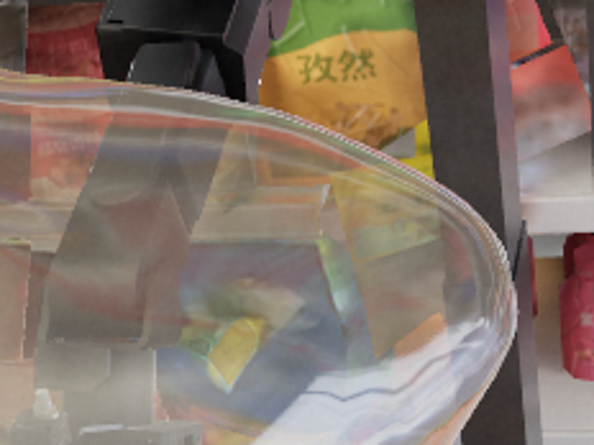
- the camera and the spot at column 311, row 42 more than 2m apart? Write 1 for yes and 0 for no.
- 0
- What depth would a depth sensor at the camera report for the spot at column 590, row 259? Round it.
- 1.8m
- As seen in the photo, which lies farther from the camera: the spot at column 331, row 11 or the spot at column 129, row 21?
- the spot at column 331, row 11
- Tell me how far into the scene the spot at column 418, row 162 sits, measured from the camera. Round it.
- 1.5m
